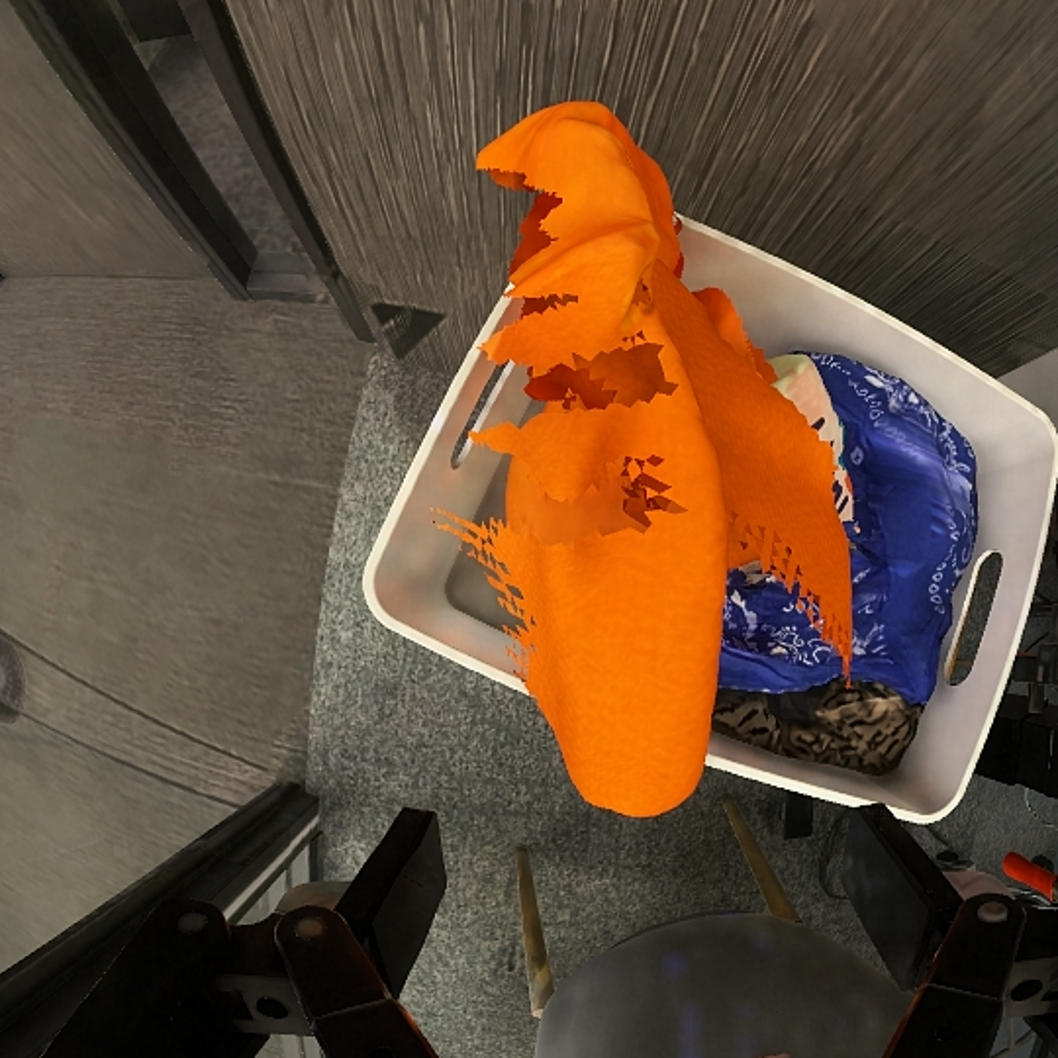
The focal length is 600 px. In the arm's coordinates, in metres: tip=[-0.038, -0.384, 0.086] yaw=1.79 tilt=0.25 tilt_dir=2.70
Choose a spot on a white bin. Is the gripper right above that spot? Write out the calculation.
White bin: pixel (962, 392)
Going straight down, the gripper lands at: (588, 716)
Error right in the image ≈ 0.269 m
Error up in the image ≈ 0.183 m
Image right, in the arm's axes = (cos(yaw), sin(yaw)) = (cos(1.79), sin(1.79)) = (-0.217, 0.976)
Image up, in the arm's axes = (-sin(yaw), cos(yaw)) = (-0.976, -0.217)
Move = error right × image right + error up × image up = 0.269 × (-0.217, 0.976) + 0.183 × (-0.976, -0.217) = (-0.237, 0.223) m
New position = tip + move = (-0.038, -0.384) + (-0.237, 0.223) = (-0.275, -0.161) m
Length of the move = √((-0.237)² + 0.223²) = 0.325 m
Lined up (within 0.02 m)? 0.325 ≥ 0.02, so no
